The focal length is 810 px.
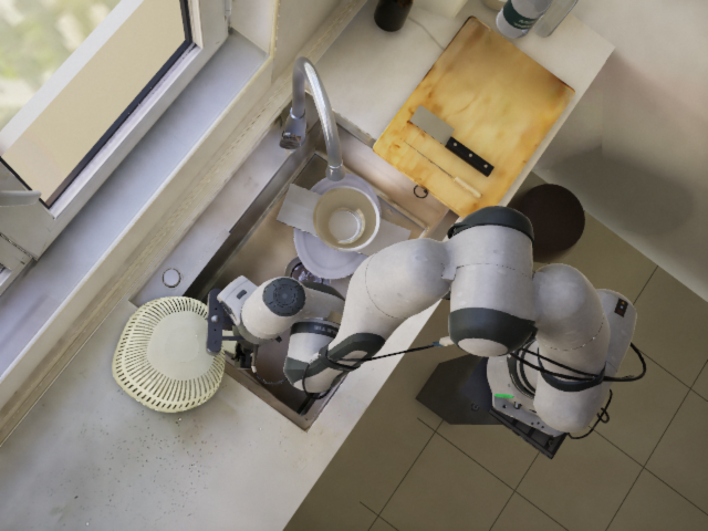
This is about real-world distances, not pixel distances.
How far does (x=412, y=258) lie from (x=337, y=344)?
226 millimetres

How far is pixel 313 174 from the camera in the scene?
1979mm

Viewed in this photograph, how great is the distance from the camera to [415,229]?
1.988 meters

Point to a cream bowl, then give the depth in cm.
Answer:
[347,215], 191.8 cm

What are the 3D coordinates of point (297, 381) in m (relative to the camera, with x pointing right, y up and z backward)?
(-0.097, -0.196, -1.378)

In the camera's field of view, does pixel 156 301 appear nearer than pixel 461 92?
Yes

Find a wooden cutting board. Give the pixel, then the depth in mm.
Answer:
[477,93], 1815 mm

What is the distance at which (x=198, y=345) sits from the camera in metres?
1.545

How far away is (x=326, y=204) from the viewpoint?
74.46 inches

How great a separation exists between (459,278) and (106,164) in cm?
69.9

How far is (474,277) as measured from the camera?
1104mm

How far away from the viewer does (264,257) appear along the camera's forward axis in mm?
1924

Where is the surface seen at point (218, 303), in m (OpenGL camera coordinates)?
(-0.250, -0.070, -1.498)

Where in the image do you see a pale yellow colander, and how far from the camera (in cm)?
(186,341), 154.3 cm

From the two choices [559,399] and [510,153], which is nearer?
[559,399]

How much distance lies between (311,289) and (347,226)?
1.709 ft

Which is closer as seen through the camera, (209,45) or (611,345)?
(611,345)

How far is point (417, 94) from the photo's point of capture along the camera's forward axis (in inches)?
70.65

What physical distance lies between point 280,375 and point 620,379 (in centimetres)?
83.5

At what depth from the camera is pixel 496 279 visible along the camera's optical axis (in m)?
1.093

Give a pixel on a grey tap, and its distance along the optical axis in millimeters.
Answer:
(299, 131), 1683 millimeters
